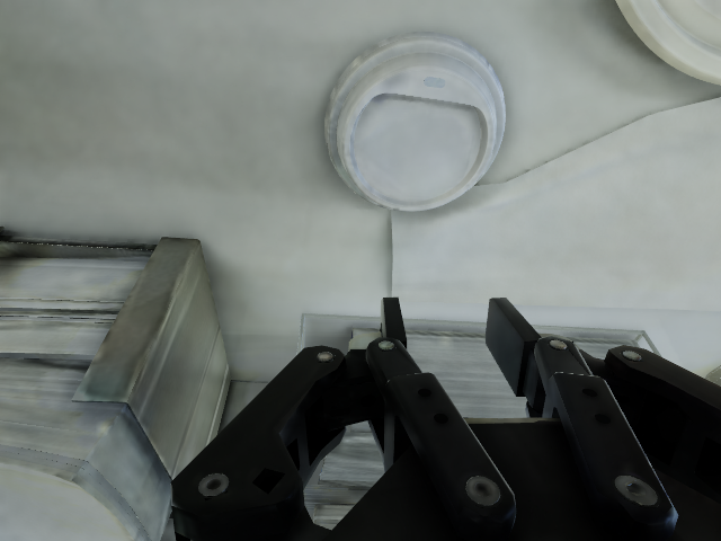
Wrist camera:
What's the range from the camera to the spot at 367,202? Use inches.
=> 9.5 inches.
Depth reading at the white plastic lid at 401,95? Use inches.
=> 7.4 inches.
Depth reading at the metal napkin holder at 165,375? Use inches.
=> 8.5 inches.
